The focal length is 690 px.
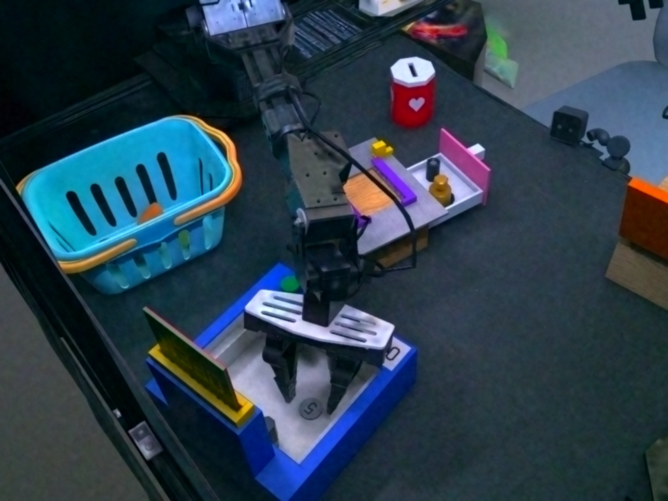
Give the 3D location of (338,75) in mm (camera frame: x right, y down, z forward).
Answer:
(9, -306, 1201)

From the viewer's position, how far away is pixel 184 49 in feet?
3.835

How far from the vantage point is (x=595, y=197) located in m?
0.972

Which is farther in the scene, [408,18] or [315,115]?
[408,18]

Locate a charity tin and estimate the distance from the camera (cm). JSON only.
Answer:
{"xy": [415, 110], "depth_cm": 107.1}

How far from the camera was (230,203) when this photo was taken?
1.009m

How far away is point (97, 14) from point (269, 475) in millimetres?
839

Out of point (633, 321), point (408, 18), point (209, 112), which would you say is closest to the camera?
point (633, 321)

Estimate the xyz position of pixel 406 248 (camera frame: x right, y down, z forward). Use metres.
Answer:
(0.096, -0.003, 0.907)

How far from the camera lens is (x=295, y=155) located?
65.1 centimetres

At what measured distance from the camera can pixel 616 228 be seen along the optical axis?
932 millimetres

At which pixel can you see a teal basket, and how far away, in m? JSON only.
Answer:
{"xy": [55, 210], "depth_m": 0.912}

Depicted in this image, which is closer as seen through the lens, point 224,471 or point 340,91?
point 224,471

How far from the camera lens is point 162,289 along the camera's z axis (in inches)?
35.89

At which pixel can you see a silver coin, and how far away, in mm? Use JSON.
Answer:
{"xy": [310, 406], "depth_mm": 760}

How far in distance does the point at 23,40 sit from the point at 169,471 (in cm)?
71.5

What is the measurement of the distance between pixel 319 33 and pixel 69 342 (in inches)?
29.20

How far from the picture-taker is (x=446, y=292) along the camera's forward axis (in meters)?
0.880

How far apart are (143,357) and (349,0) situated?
2.797 ft

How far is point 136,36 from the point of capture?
49.17 inches
